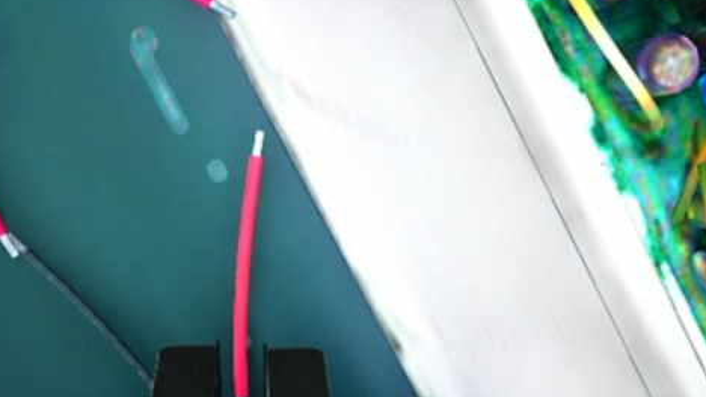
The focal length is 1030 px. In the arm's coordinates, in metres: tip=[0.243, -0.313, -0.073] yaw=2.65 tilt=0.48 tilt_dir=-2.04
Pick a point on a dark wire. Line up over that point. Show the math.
Dark wire: at (53, 278)
Where the gripper would land: (245, 335)
Gap right in the picture ≈ -0.034 m
Gap up in the picture ≈ 0.010 m
Picture right, in the arm's axes = (cos(yaw), sin(yaw)) = (cos(2.65), sin(2.65)) = (-0.882, 0.472)
Picture up, in the arm's axes = (-sin(yaw), cos(yaw)) = (-0.472, -0.882)
Move = gap right · picture right + gap up · picture up = -0.034 · (-0.882, 0.472) + 0.010 · (-0.472, -0.882) = (0.025, -0.025) m
New position = tip + move = (0.243, -0.313) + (0.025, -0.025) = (0.268, -0.338) m
Length of the move = √(0.025² + (-0.025)²) = 0.035 m
Lined up to begin with (within 0.02 m)? 0.035 ≥ 0.02, so no
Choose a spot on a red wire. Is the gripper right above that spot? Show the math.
Red wire: at (251, 183)
Where the gripper would land: (245, 335)
Gap right in the picture ≈ 0.001 m
Gap up in the picture ≈ 0.028 m
Picture right, in the arm's axes = (cos(yaw), sin(yaw)) = (cos(2.65), sin(2.65)) = (-0.882, 0.472)
Picture up, in the arm's axes = (-sin(yaw), cos(yaw)) = (-0.472, -0.882)
Move = gap right · picture right + gap up · picture up = 0.001 · (-0.882, 0.472) + 0.028 · (-0.472, -0.882) = (-0.014, -0.024) m
New position = tip + move = (0.243, -0.313) + (-0.014, -0.024) = (0.229, -0.337) m
Length of the move = √((-0.014)² + (-0.024)²) = 0.028 m
Lined up (within 0.02 m)? 0.028 ≥ 0.02, so no
